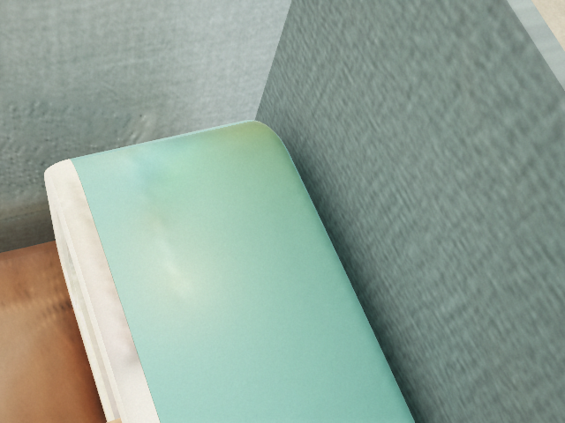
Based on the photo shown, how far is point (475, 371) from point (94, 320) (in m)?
0.144

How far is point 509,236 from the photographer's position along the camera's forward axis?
0.663ft

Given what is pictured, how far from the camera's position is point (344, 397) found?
0.847 ft

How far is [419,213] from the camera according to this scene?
24.6cm

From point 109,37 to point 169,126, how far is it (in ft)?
0.273

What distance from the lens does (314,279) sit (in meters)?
0.278

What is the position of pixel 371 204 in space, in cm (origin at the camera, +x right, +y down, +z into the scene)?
(3.7, -0.3, 27.8)

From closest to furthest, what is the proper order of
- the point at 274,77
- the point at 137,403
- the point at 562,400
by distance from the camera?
the point at 562,400
the point at 137,403
the point at 274,77

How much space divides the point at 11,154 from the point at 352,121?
240 mm

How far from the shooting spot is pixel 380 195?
0.269 meters

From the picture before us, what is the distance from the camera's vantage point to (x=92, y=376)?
0.387 m

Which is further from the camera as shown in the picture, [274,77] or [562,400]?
[274,77]

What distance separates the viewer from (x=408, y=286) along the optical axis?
26.6 cm

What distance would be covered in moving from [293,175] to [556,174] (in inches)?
5.53

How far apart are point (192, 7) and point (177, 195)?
166mm

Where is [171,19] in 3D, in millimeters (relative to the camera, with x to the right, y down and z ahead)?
(-67, -116, 399)

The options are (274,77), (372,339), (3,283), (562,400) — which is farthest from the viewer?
(3,283)

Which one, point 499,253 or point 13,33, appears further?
point 13,33

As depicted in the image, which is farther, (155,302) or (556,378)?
(155,302)

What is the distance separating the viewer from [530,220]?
0.192 m

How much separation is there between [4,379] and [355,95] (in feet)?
0.851

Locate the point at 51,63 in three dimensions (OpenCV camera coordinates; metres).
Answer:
(-0.133, -0.085, 0.381)

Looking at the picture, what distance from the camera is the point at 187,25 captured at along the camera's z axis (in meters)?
0.407
